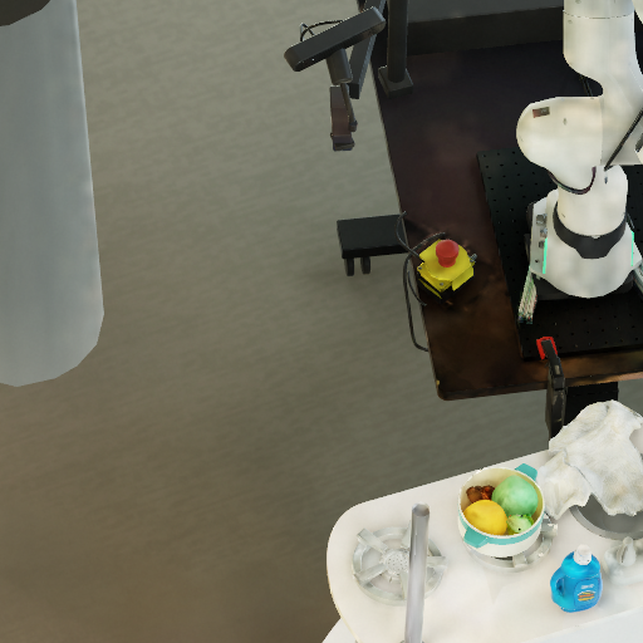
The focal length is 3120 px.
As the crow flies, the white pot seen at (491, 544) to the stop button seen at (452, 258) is 85cm.
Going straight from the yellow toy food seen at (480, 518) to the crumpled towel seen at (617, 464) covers 27cm.
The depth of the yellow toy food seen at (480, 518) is 441cm.
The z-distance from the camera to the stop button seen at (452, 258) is 515cm.
